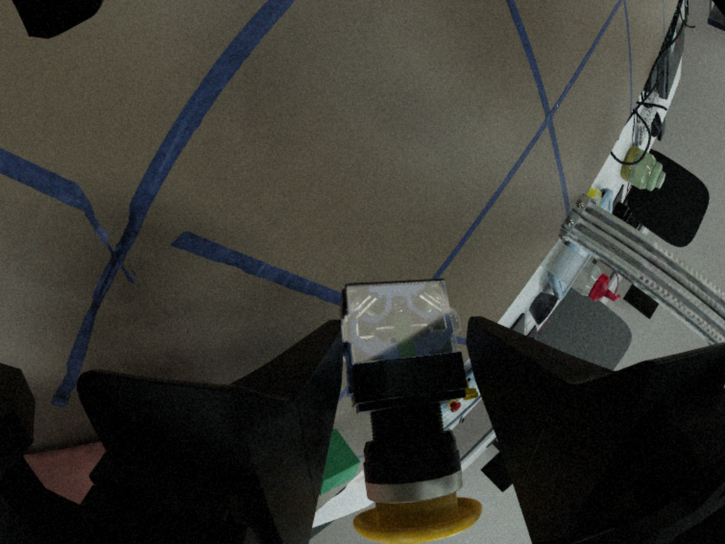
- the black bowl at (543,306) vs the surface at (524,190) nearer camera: the surface at (524,190)
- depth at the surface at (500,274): 394mm
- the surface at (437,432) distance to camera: 90mm
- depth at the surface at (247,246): 175mm
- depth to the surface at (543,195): 356mm
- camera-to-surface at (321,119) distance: 159mm
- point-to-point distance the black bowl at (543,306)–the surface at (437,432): 858mm
